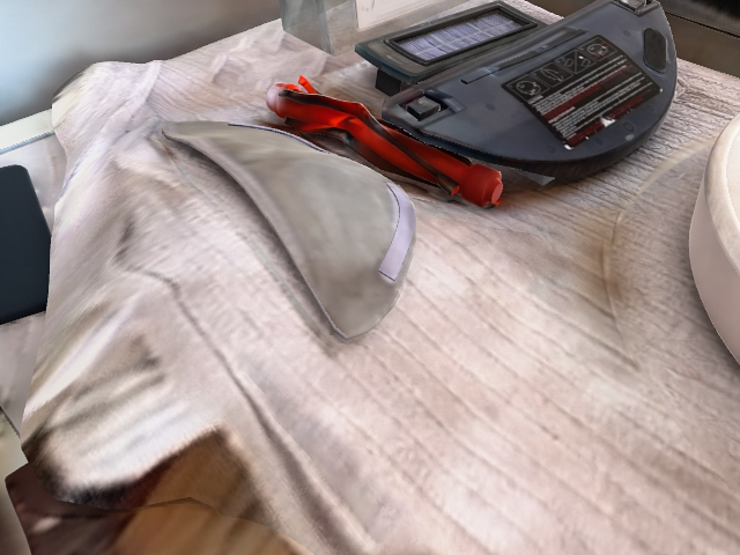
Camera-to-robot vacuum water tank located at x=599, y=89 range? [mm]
520 mm
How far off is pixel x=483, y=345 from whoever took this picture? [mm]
366 mm
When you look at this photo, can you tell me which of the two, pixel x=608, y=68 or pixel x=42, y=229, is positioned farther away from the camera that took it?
pixel x=608, y=68
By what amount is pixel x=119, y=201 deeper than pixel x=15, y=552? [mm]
107 mm
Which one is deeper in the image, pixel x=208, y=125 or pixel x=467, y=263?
pixel x=208, y=125
